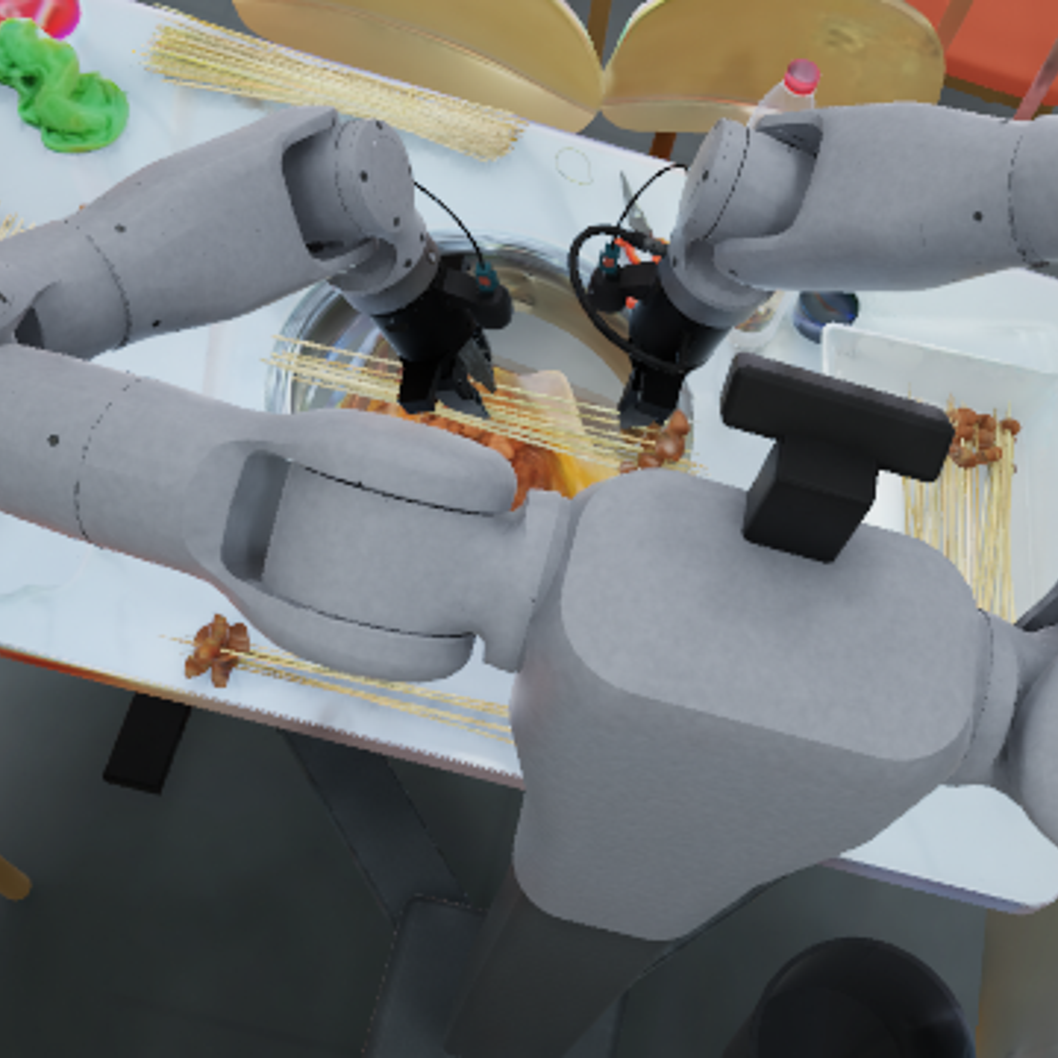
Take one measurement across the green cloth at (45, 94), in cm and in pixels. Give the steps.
Physical span ≈ 8.1 cm
Opposite edges: (23, 122), (77, 56)
Span in the image = √((77 - 23)² + (122 - 56)²) = 85 px
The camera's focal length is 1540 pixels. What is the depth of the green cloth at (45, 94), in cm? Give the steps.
Depth = focal length × physical span / span in the image = 1540 × 8.1 / 85 = 146.8 cm
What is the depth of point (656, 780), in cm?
79.2
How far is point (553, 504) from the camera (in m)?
0.78
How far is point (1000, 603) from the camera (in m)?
1.46
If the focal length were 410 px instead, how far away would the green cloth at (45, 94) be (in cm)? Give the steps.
Depth = focal length × physical span / span in the image = 410 × 8.1 / 85 = 39.1 cm
